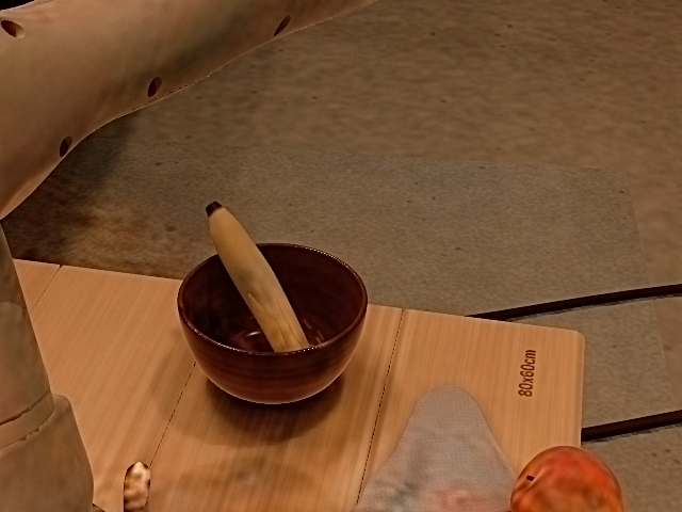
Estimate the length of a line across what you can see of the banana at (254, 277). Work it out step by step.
Real size: about 3.0 cm
Edge pixels: (237, 288), (271, 268)
Size in pixels = sqrt((271 - 237)^2 + (288 - 268)^2) = 39 px
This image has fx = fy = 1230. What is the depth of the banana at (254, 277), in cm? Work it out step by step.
Distance = focal length * real size / size in pixels = 1230 * 3.0 / 39 = 94.6 cm
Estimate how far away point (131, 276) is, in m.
1.061
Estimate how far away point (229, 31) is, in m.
0.518
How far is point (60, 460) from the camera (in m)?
0.490
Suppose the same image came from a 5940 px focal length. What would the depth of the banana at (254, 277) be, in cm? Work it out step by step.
Distance = focal length * real size / size in pixels = 5940 * 3.0 / 39 = 456.9 cm
